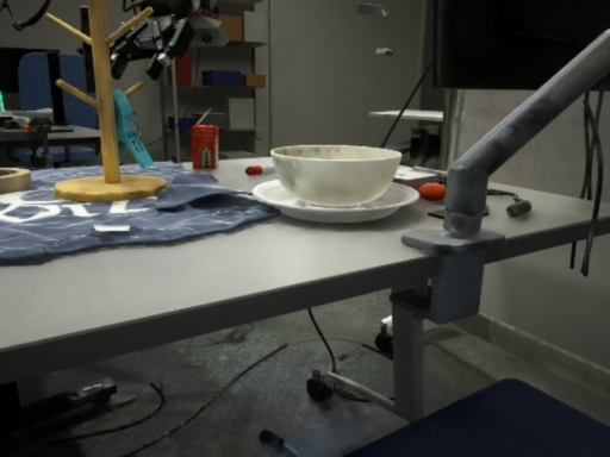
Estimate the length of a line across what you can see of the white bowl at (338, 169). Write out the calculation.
Actual size ≈ 15.1 cm
Opposite edges: (277, 176), (394, 176)
Size in the image = 394 - 277 = 117 px
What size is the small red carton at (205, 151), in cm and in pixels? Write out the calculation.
Actual size ≈ 8.6 cm
Opposite edges: (205, 126), (205, 168)
Size in the image = 168 - 126 = 42 px
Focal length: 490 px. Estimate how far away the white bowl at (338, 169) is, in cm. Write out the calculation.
Depth = focal length · actual size / size in the image = 490 · 15.1 / 117 = 63.2 cm
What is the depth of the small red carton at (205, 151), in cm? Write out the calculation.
Depth = focal length · actual size / size in the image = 490 · 8.6 / 42 = 100.3 cm
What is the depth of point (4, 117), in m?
1.157
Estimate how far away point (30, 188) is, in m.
0.782
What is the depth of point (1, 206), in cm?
65.4
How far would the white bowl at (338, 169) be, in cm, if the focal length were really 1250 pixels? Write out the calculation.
Depth = focal length · actual size / size in the image = 1250 · 15.1 / 117 = 161.3 cm
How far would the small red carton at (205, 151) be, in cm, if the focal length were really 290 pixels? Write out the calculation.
Depth = focal length · actual size / size in the image = 290 · 8.6 / 42 = 59.4 cm
